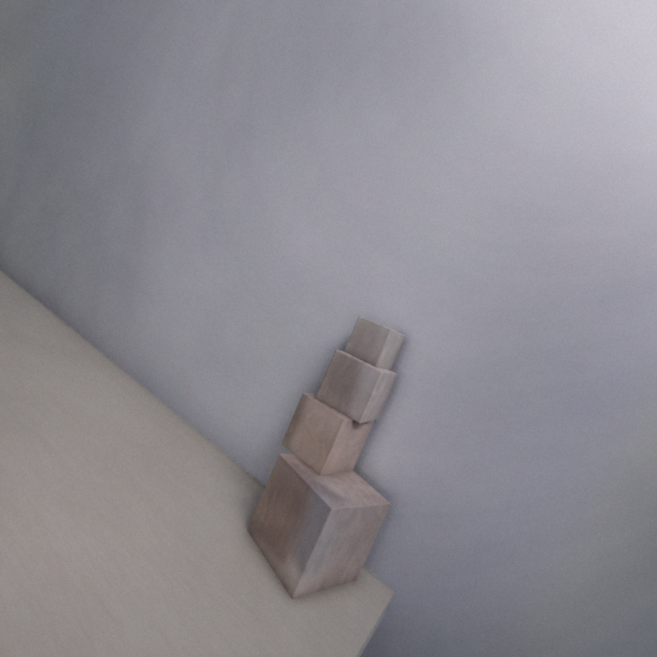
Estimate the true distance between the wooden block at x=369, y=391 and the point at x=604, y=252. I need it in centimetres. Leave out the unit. 23.0
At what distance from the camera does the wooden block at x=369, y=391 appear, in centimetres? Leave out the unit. 34.0
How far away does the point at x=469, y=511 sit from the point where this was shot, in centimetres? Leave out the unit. 33.4
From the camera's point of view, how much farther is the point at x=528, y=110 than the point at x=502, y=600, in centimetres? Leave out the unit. 5.5
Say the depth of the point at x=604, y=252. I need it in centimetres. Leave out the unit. 31.7
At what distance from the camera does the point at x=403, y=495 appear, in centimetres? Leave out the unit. 36.4
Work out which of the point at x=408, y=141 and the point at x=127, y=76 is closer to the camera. point at x=408, y=141
